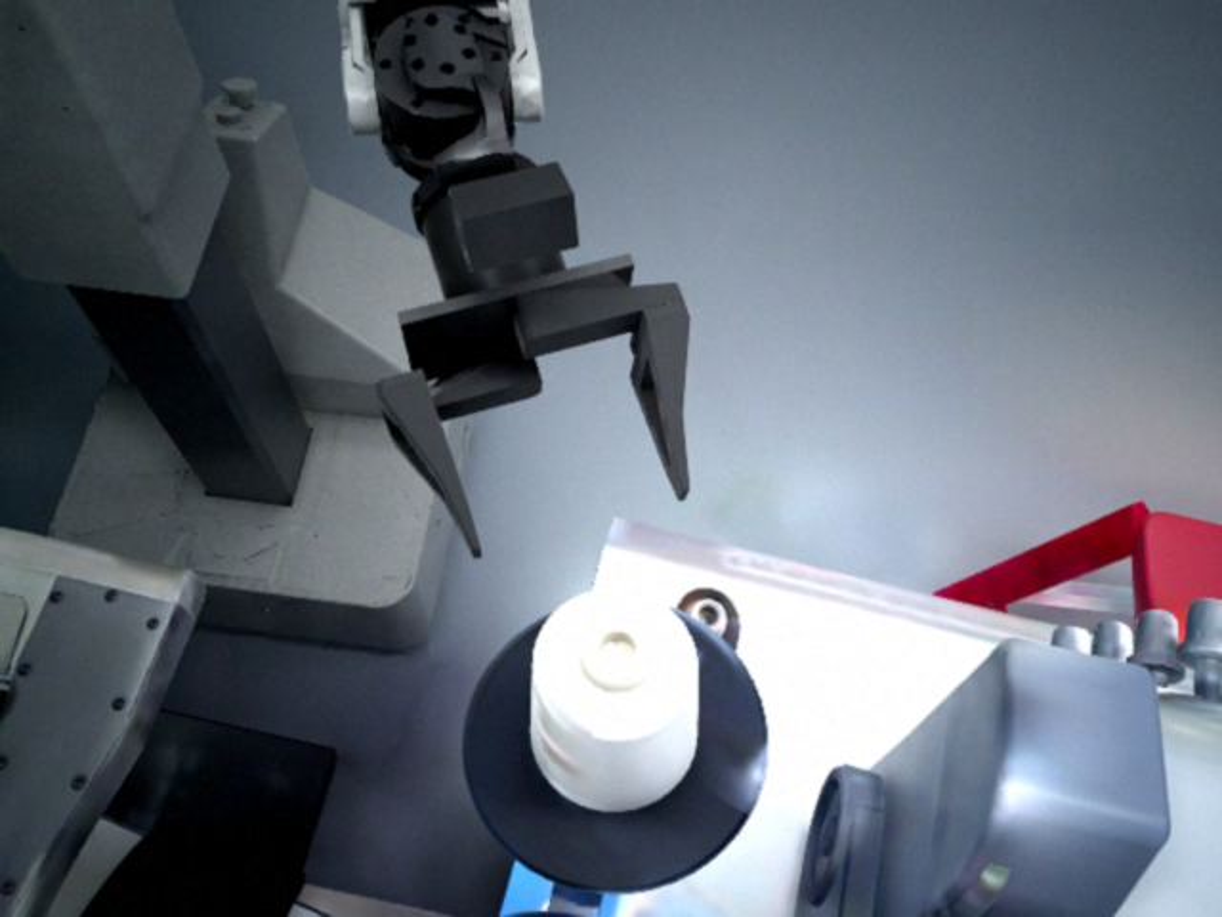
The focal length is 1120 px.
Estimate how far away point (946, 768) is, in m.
0.578
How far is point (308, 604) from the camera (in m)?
1.499
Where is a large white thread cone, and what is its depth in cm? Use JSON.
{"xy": [636, 667], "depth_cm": 40.3}
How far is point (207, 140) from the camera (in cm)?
105.6
